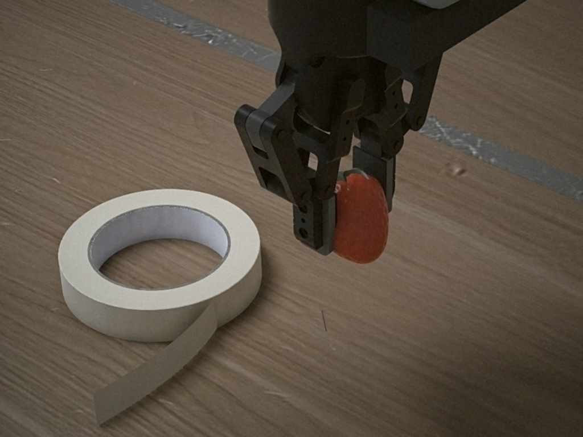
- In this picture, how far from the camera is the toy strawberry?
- 97.5 cm
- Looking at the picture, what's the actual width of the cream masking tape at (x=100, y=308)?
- 11.4 cm
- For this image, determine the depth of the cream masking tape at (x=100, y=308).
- 107.3 cm
